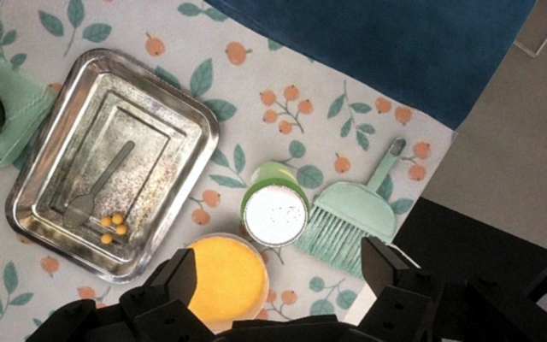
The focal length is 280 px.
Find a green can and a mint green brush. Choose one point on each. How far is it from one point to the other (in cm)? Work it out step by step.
Green can: at (272, 209), depth ≈ 22.2 cm
Mint green brush: at (334, 196), depth ≈ 35.8 cm
Offset across the image ≈ 7.9 cm
Depth offset = 35.8 − 22.2 = 13.6 cm
Straight-line distance = √(offset across the image² + depth offset²) = √(7.9² + 13.6²) = 15.7 cm
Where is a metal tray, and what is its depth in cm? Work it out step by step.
Position in the image: (114, 94)
Opposite edges: (65, 258), (159, 77)
Size in pixels = √((159 − 65)² + (258 − 77)²) = 204 px
Actual size ≈ 25.5 cm
Depth = focal length × actual size / size in pixels = 280 × 25.5 / 204 = 35.0 cm
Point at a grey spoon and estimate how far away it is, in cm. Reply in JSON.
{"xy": [74, 210], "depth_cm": 35.7}
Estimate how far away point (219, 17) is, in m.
0.325
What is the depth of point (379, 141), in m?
0.359
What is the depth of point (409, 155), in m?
0.361
